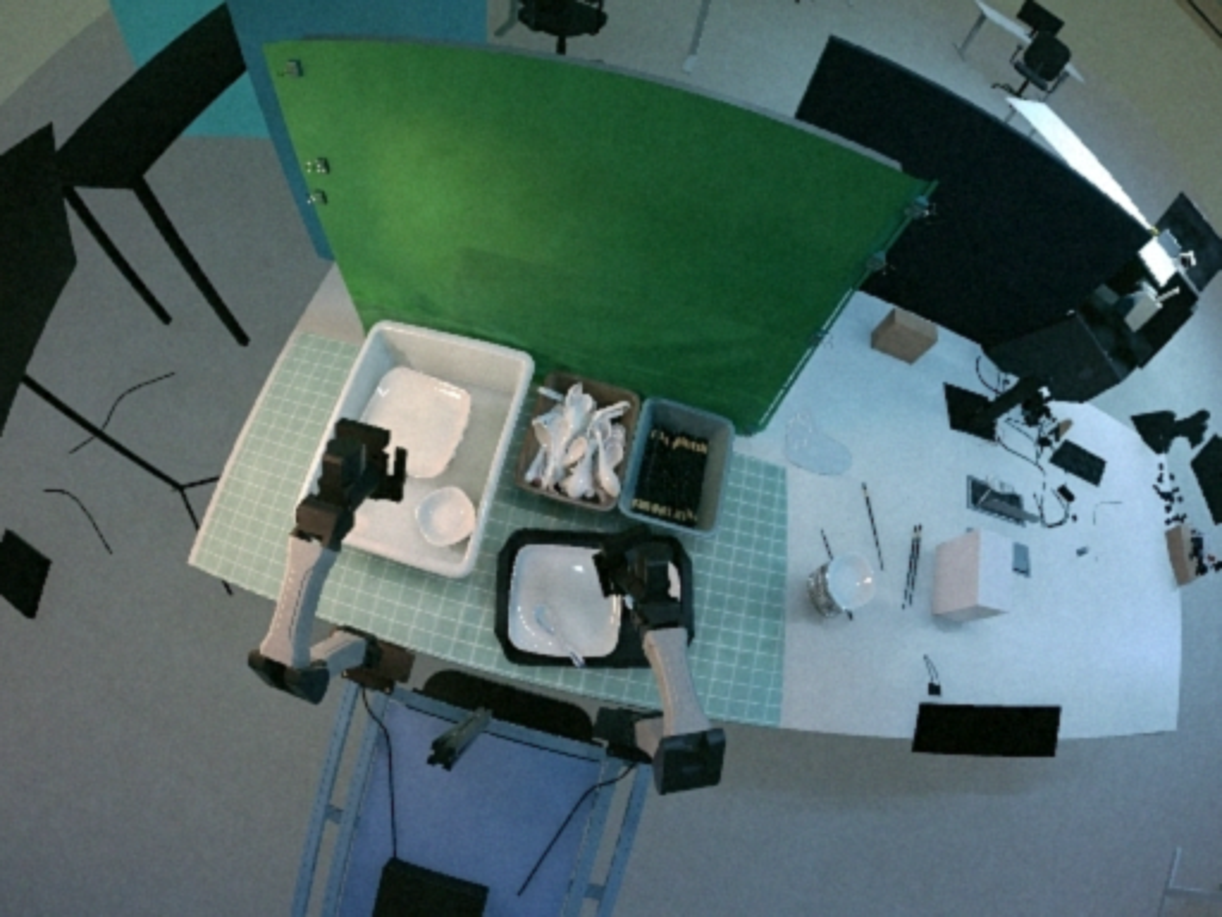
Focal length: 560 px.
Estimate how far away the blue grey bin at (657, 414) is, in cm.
128.2
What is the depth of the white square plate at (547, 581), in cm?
123.3
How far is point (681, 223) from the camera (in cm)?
80.7
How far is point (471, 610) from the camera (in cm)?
115.9
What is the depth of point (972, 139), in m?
1.056
